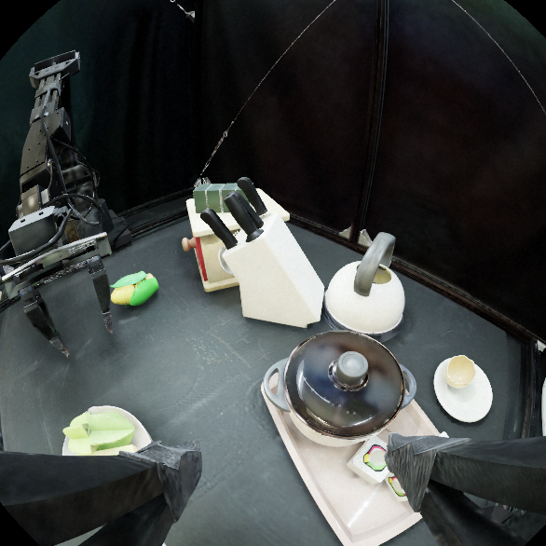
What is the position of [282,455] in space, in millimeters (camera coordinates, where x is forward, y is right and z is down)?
(197, 8, 179)

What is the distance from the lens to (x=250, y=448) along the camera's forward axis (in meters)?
0.203

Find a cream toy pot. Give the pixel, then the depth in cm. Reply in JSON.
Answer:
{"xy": [284, 406], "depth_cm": 19.2}

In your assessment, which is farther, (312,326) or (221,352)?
(312,326)

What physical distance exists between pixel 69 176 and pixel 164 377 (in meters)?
0.493

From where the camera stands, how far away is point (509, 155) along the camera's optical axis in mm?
220

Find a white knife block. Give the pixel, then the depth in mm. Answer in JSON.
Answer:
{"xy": [288, 286], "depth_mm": 292}

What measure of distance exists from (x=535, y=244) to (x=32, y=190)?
27.64 inches

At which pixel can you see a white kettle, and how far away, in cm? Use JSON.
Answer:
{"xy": [378, 306], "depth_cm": 29.3}

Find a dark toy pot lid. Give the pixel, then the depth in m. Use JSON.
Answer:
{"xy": [366, 387], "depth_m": 0.185}

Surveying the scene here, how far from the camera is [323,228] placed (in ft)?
1.807

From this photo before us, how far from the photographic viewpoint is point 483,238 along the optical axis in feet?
1.015

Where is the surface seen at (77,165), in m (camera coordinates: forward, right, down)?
(0.397, -0.439, -0.244)

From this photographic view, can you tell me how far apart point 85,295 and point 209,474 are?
393 mm

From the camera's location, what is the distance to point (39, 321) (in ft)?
0.617

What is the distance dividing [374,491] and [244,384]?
0.187 meters

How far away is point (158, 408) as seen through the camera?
23.2 centimetres

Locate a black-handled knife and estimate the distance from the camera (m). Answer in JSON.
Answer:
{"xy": [228, 238], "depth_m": 0.280}

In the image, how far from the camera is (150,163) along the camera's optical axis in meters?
0.658

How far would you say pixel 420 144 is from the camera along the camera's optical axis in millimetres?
326

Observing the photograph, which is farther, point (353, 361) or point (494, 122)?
point (494, 122)

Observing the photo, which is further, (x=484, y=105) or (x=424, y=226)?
(x=424, y=226)
